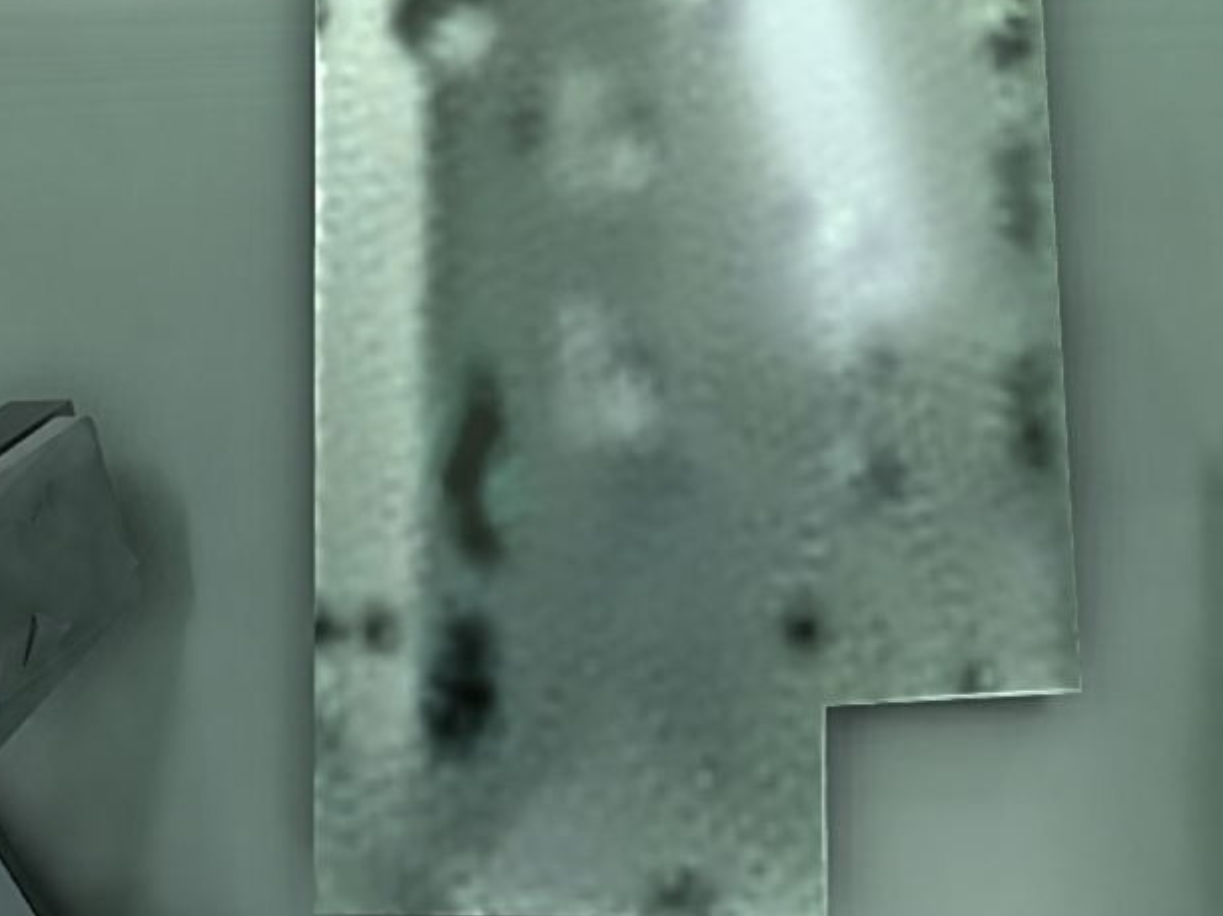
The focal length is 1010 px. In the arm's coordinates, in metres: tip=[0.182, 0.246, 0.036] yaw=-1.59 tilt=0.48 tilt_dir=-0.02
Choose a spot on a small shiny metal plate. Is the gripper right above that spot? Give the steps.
Small shiny metal plate: at (761, 240)
Spot straight below the gripper: (708, 484)
Gap right in the image: about 0.005 m
Gap up in the image: about 0.018 m
Image right, in the arm's axes = (cos(yaw), sin(yaw)) = (cos(-1.59), sin(-1.59)) = (-0.019, -1.000)
Image up, in the arm's axes = (-sin(yaw), cos(yaw)) = (1.000, -0.019)
Move = gap right * image right + gap up * image up = 0.005 * (-0.019, -1.000) + 0.018 * (1.000, -0.019) = (0.018, -0.005) m
New position = tip + move = (0.182, 0.246) + (0.018, -0.005) = (0.200, 0.241) m
Distance to move = sqrt(0.018^2 + (-0.005)^2) = 0.019 m
Lined up (within 0.02 m)? 0.019 < 0.02, so yes
